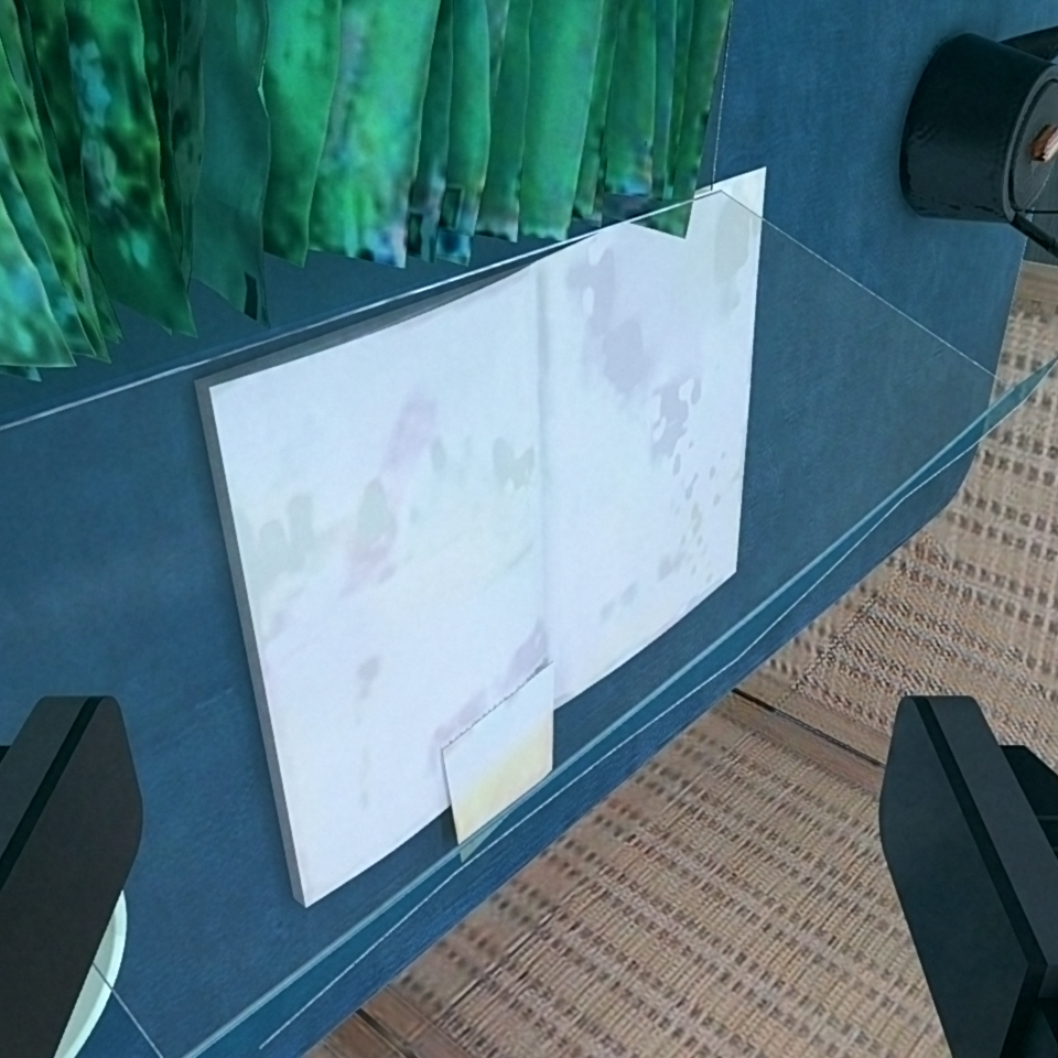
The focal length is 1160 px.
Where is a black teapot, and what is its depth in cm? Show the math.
Position in the image: (970, 77)
Edge pixels: (989, 222), (1052, 26)
Apparent size = sqrt((1052 - 989)^2 + (222 - 26)^2) = 206 px
Actual size: about 10.7 cm
Distance = focal length * actual size / apparent size = 1160 * 10.7 / 206 = 60.3 cm
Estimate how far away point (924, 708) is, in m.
0.120
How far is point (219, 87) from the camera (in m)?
0.213
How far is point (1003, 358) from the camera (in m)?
0.950
